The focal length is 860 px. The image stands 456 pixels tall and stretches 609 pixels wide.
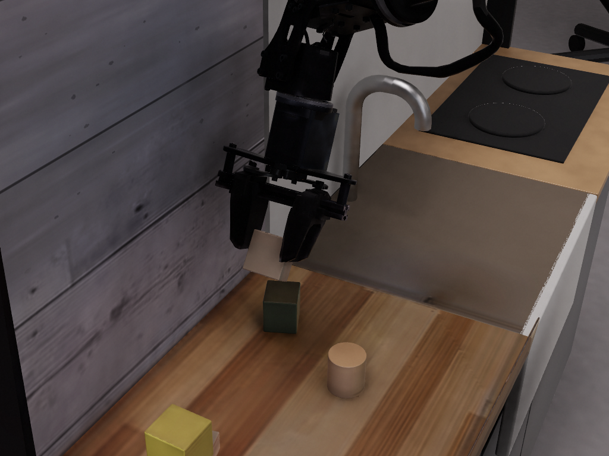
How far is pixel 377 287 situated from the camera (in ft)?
2.450

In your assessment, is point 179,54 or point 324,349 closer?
point 179,54

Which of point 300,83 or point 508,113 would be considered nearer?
point 300,83

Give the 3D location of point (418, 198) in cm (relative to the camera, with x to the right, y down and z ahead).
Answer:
(11.6, -3.0, 87.8)

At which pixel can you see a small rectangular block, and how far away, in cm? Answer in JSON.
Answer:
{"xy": [263, 243], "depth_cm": 59.6}

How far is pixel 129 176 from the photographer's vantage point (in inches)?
22.18

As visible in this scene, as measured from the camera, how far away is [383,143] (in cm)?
98.2

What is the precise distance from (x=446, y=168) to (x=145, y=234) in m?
0.433

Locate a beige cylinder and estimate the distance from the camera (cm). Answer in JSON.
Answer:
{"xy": [343, 380], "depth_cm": 62.0}

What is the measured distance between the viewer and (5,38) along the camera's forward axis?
43.7cm

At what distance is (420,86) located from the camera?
3.444 feet

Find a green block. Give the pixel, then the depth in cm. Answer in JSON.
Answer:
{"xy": [279, 298], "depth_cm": 67.9}

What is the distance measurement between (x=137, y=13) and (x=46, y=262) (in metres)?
0.160

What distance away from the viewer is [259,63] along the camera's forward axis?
67.8cm

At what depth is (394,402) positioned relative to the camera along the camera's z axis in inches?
24.68

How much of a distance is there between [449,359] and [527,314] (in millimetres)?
94

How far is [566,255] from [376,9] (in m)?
0.384

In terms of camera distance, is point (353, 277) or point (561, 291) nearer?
point (353, 277)

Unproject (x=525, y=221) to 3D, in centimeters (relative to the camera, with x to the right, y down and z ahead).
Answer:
(21.6, -0.6, 84.3)

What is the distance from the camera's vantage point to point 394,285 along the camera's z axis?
750mm
